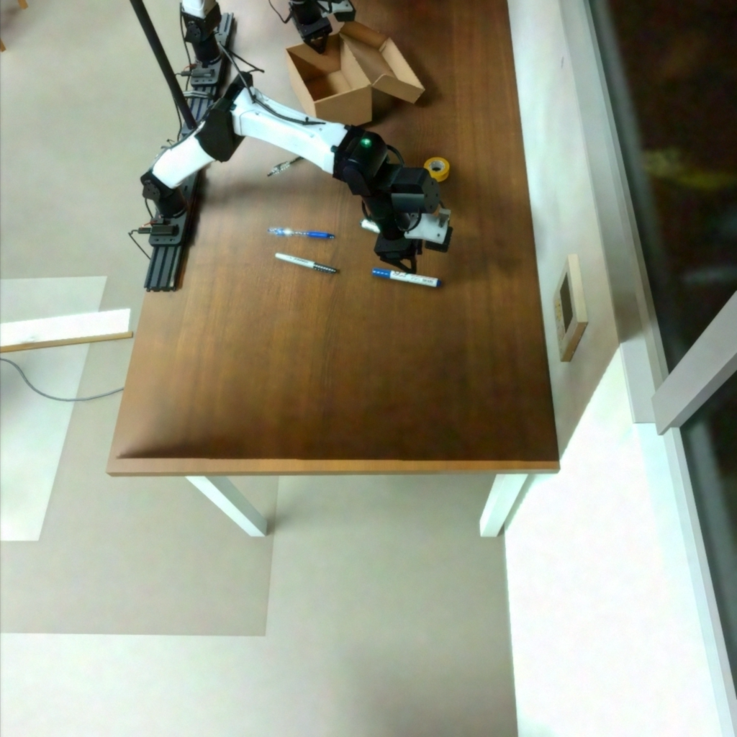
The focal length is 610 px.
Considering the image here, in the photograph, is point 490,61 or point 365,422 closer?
point 365,422

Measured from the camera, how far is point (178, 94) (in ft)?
4.467

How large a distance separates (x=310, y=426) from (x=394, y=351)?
0.213 metres

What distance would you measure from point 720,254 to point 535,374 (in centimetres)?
56.9

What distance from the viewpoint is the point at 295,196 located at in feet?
4.474

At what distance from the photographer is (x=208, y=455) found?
43.01 inches

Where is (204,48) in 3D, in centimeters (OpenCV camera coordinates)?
(-40.4, -78.6, 150.7)

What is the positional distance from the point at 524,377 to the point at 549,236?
0.262 metres

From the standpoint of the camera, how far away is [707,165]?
58.8 centimetres

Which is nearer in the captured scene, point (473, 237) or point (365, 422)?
point (365, 422)

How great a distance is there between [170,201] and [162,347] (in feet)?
1.036

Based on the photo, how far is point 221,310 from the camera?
123.6 centimetres

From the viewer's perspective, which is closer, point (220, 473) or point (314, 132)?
point (314, 132)

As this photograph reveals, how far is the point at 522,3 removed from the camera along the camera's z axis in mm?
1396

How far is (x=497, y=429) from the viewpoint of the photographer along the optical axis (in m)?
1.076

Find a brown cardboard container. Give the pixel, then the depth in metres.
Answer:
(357, 66), 1.375 metres

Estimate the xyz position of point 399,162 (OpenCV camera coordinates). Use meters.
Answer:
(0.069, -0.467, 1.388)

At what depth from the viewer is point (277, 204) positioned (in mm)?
1356
